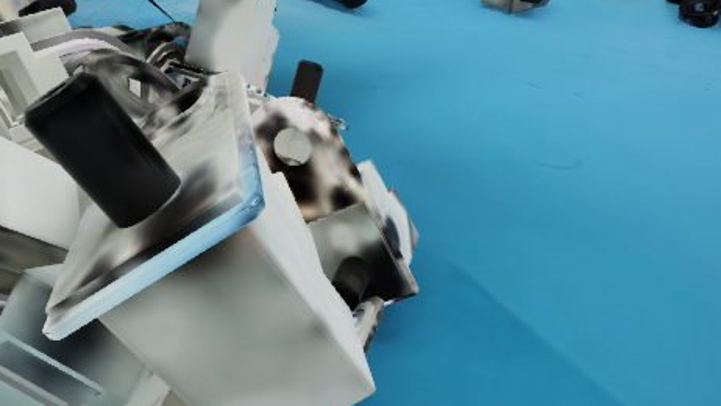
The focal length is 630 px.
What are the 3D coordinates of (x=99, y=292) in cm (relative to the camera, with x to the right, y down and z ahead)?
(-1.7, 0.6, 4.1)

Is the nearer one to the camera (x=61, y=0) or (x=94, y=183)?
(x=94, y=183)

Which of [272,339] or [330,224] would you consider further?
[330,224]

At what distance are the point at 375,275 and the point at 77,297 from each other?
72mm

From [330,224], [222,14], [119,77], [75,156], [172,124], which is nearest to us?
[75,156]

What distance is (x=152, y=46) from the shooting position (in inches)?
7.84

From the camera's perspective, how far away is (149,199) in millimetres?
44

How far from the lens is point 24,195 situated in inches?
2.51

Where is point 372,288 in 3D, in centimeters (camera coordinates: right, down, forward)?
(0.2, 1.5, 11.0)

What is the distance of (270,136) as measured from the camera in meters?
0.105

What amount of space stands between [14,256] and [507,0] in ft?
1.016

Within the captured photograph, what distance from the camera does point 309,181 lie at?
10.7cm

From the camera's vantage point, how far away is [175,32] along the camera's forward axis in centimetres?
20.4

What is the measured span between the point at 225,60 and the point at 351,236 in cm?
5.0

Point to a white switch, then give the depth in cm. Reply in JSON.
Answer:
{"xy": [239, 250], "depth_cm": 4.3}

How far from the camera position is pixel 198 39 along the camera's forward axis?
5.20 inches

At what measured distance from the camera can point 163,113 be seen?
0.071 meters
